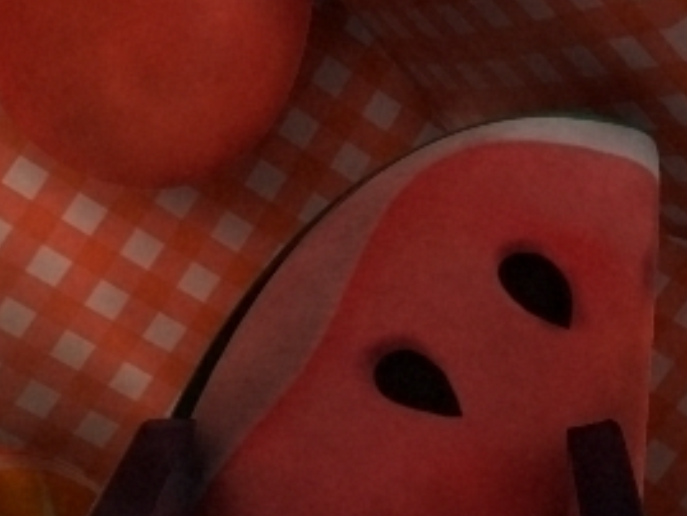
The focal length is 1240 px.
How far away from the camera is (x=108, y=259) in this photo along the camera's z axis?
21.0 cm

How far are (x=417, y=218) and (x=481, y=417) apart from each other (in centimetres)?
2.7

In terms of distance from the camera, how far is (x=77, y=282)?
209 mm

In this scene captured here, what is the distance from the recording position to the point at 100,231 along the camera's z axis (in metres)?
0.209

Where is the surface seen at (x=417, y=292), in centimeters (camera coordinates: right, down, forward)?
(0.9, 0.4, 14.5)

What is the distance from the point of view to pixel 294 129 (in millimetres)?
215

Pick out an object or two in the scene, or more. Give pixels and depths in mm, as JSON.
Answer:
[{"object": "red toy fruit", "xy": [203, 8], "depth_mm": 149}]

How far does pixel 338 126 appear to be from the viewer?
0.712 feet

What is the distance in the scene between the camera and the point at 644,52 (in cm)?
15.4

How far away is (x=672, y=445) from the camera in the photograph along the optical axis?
0.567ft

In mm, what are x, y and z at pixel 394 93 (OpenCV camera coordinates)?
(9, -29, 220)

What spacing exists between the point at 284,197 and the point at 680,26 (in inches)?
3.42

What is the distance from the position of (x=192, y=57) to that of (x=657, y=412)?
0.082m

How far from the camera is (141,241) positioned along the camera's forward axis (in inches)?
8.28
